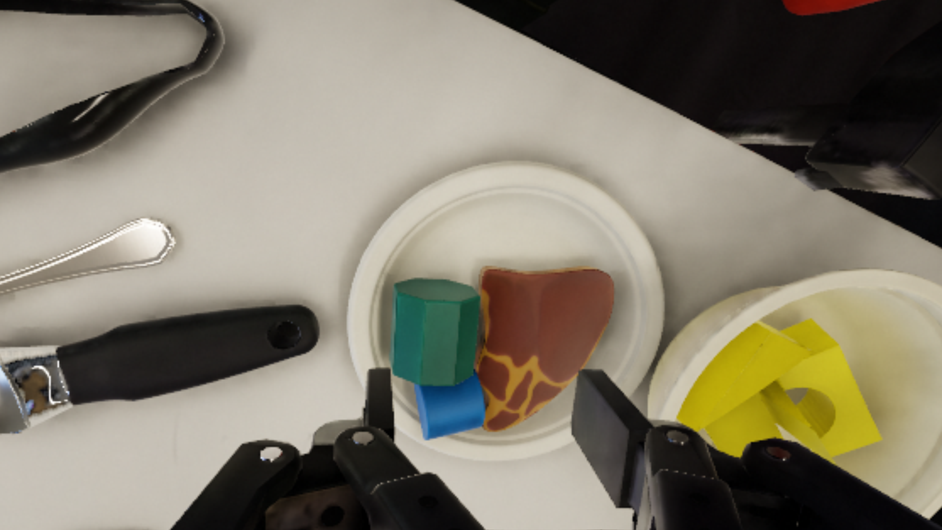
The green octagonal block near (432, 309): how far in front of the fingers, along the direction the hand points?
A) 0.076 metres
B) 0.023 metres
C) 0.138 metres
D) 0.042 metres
A) 0.076 metres
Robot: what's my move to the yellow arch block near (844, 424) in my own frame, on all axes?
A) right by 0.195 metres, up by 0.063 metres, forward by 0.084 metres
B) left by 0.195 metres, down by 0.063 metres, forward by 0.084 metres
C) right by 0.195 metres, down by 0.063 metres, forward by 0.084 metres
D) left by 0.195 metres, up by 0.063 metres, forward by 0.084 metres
C) right by 0.195 metres, down by 0.063 metres, forward by 0.084 metres
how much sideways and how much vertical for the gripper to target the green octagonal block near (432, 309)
Left by 0.008 metres, up by 0.001 metres.
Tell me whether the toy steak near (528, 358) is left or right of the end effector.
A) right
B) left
A) right
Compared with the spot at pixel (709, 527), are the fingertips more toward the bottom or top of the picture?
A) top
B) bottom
A) top
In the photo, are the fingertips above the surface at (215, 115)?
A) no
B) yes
A) no
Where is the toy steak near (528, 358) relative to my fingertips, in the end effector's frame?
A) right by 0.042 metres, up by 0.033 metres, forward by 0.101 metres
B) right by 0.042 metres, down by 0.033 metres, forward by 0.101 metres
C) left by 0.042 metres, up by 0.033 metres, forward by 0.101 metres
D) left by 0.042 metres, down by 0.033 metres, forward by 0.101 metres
B) right by 0.042 metres, down by 0.033 metres, forward by 0.101 metres
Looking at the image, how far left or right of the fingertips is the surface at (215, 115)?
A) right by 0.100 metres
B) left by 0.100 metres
B) left by 0.100 metres
